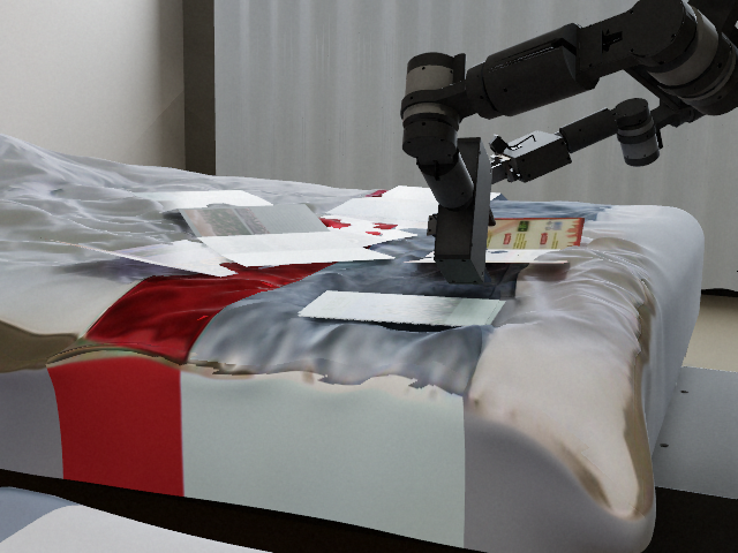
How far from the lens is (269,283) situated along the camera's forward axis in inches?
54.33

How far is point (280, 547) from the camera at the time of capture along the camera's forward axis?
1.306 meters

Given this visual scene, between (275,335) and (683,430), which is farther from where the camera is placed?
(683,430)

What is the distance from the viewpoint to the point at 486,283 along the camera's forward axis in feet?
4.650

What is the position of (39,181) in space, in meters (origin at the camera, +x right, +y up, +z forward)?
(-0.649, 0.188, 2.151)

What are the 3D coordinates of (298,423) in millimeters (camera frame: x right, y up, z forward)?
(-76, -158, 1174)

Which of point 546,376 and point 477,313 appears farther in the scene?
point 477,313

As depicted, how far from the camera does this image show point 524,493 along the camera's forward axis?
1.095 m

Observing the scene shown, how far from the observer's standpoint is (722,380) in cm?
172.1

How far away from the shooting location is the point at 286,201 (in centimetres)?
210.8

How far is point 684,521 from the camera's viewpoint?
129.3 centimetres

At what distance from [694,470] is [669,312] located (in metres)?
0.279

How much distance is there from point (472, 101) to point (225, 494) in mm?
514

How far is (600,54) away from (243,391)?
51.4 centimetres

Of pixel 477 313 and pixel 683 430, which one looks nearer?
pixel 477 313

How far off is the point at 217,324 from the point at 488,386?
332 mm

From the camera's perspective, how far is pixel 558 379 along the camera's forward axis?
1.089 m
